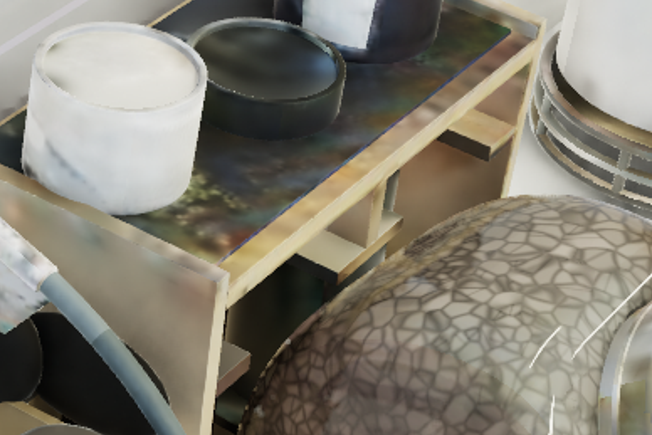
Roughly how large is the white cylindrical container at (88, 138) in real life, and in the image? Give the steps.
True size ≈ 6.3 cm
Edge pixels: (28, 103), (197, 131)
Size in pixels = sqrt((197 - 28)^2 + (131 - 103)^2) = 171 px
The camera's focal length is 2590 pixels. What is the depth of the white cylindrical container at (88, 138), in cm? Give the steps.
Distance = focal length * true size / size in pixels = 2590 * 6.3 / 171 = 95.4 cm
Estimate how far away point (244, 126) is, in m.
0.997
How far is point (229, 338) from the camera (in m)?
1.161
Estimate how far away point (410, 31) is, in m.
1.049
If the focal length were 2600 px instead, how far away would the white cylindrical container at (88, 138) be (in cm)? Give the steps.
Distance = focal length * true size / size in pixels = 2600 * 6.3 / 171 = 95.8 cm
